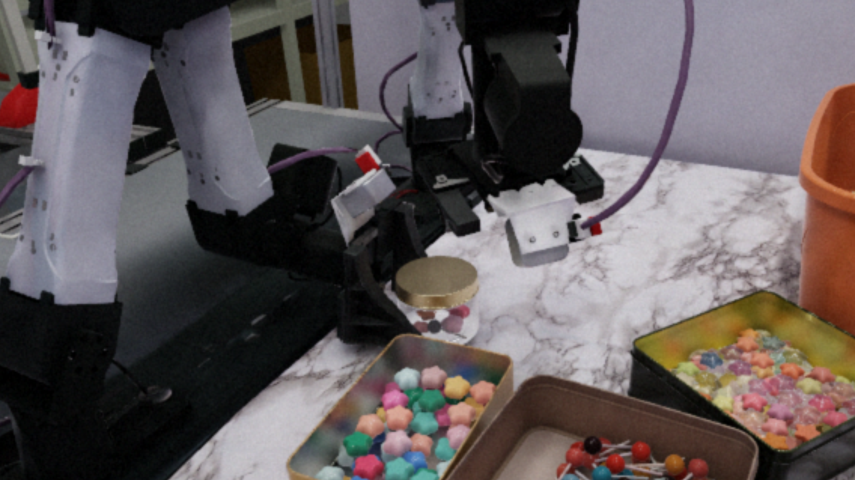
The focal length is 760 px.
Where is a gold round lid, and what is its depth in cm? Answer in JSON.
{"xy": [420, 288], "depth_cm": 73.2}
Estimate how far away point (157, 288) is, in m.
0.880
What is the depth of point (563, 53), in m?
1.200
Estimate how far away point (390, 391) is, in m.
0.653
